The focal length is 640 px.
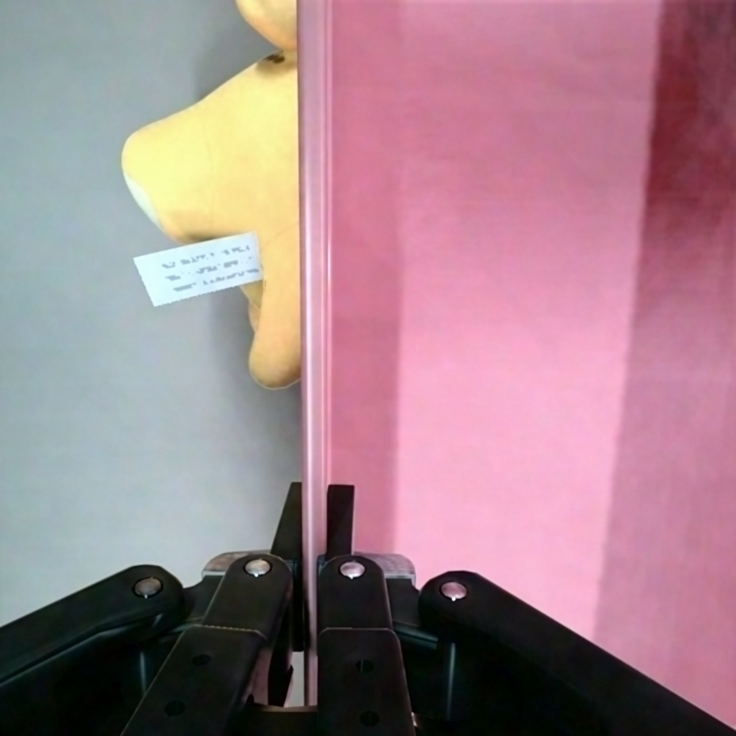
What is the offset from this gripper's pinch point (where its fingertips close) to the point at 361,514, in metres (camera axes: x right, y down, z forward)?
(0.009, 0.016, 0.073)

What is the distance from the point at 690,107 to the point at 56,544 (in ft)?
1.377

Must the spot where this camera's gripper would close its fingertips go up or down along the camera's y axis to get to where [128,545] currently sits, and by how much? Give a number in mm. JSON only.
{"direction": "down", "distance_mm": 79}

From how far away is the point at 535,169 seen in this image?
212 millimetres

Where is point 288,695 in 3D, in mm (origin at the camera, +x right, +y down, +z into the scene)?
(-15, 60, 117)

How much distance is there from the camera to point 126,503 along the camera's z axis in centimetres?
41.2

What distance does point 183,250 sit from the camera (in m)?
0.248

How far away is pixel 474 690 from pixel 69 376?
34.4 centimetres

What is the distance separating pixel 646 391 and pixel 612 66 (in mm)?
114

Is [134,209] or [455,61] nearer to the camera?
[455,61]

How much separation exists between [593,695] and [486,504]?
0.505 feet

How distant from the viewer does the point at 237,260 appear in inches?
10.05

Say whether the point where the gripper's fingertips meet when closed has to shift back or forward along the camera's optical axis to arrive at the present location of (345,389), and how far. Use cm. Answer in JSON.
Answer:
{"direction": "forward", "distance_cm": 6.1}

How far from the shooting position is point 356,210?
0.684ft

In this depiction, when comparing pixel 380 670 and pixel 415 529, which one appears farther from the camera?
pixel 415 529

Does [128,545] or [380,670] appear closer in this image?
[380,670]

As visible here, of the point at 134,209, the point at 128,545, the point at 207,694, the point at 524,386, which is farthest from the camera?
the point at 128,545

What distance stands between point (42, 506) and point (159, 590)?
0.345 m

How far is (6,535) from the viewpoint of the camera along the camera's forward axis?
40.5 centimetres

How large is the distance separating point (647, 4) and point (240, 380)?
290 millimetres

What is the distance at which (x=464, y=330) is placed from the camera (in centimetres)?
22.3

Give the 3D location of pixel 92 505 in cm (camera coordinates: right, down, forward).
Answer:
(-17.7, 8.8, 40.9)

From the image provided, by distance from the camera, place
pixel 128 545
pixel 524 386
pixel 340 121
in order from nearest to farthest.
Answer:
pixel 340 121 → pixel 524 386 → pixel 128 545

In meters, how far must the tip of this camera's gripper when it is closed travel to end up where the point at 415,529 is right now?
0.085

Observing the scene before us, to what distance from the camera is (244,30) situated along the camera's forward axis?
353 millimetres

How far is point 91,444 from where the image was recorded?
0.398 metres

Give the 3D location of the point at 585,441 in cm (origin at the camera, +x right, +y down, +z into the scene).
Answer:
(8.2, 2.8, 23.9)
